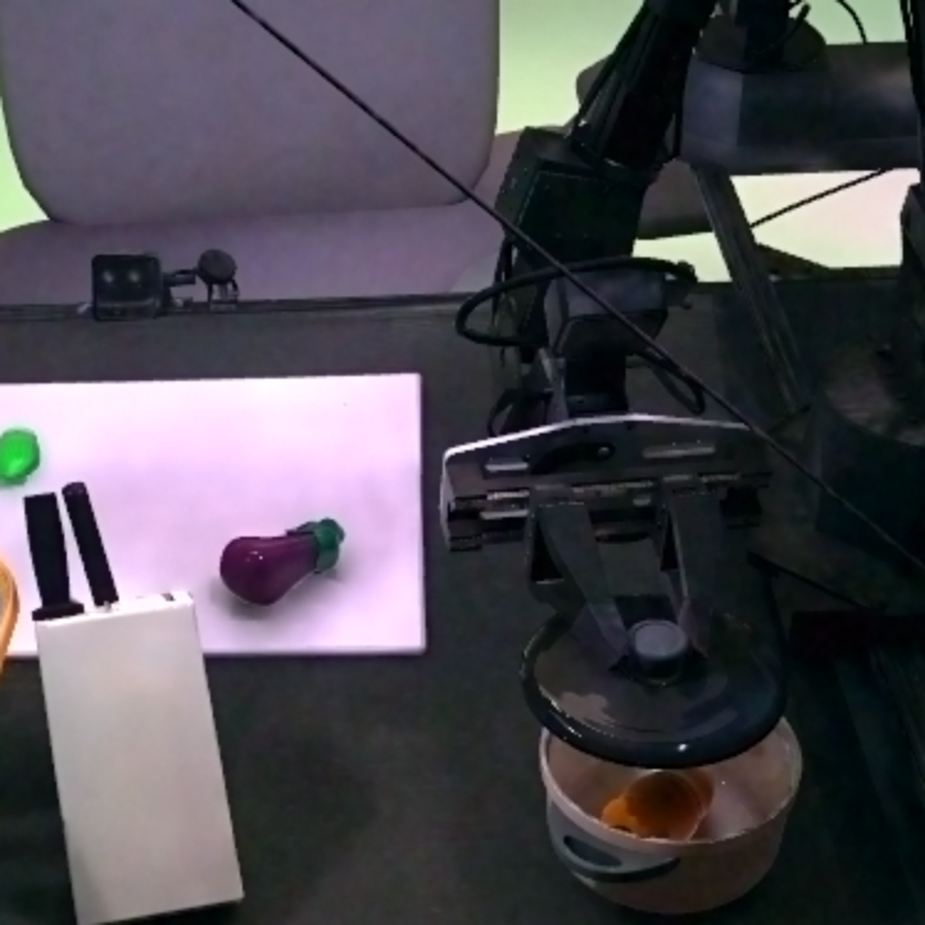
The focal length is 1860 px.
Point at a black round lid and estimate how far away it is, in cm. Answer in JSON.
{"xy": [641, 713], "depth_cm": 78.6}
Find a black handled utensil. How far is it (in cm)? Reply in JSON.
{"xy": [43, 545], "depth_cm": 81.7}
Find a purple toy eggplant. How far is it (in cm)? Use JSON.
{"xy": [260, 579], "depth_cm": 100.7}
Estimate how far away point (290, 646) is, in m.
0.997
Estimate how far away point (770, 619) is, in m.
1.004
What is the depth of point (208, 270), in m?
1.289
